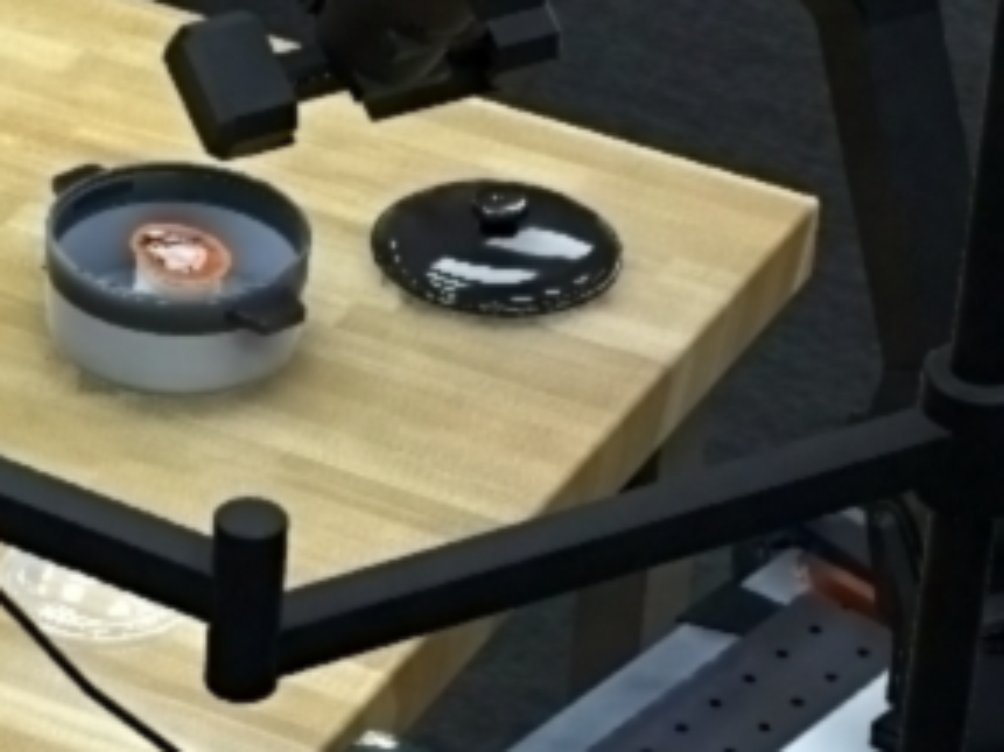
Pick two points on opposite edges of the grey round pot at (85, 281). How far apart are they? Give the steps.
Actual span ≈ 12.1 cm
Edge pixels: (45, 279), (307, 279)
Span in pixels = 307 - 45 = 262 px
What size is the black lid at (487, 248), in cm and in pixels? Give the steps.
Actual span ≈ 12.0 cm
Edge pixels: (371, 248), (622, 248)
Span in pixels = 622 - 371 = 251 px
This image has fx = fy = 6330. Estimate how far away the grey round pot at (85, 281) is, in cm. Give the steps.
Distance from the camera = focal length · actual span / span in pixels = 6330 · 12.1 / 262 = 292.3 cm
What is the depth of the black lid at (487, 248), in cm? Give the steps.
Distance from the camera = focal length · actual span / span in pixels = 6330 · 12.0 / 251 = 302.6 cm
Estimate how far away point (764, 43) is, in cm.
466.8
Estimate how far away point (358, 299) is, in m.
3.014
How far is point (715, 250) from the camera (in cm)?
305.9
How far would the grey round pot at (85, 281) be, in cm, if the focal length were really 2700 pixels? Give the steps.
Distance from the camera = focal length · actual span / span in pixels = 2700 · 12.1 / 262 = 124.7 cm
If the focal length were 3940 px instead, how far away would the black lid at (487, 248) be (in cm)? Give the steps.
Distance from the camera = focal length · actual span / span in pixels = 3940 · 12.0 / 251 = 188.4 cm
